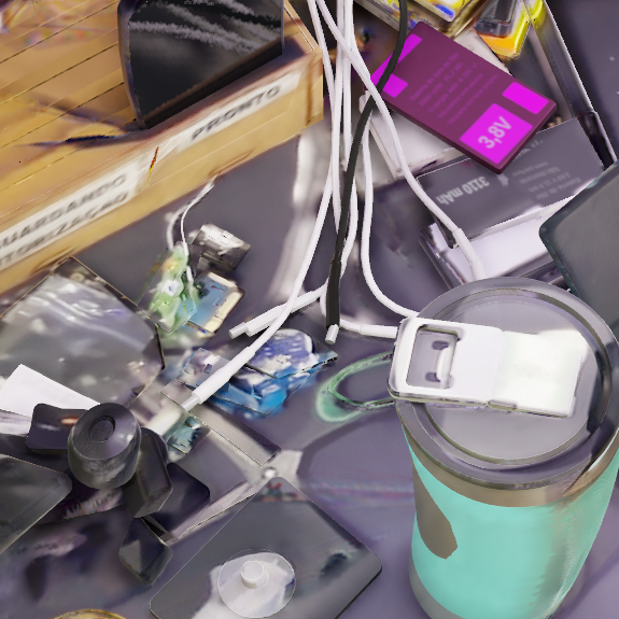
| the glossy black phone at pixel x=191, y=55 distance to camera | 1.39 meters |
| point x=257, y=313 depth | 1.45 meters |
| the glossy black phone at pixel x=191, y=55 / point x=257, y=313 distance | 0.13 meters |
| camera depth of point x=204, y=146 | 1.45 meters |
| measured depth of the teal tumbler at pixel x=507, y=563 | 1.29 meters |
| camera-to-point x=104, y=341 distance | 1.43 meters |
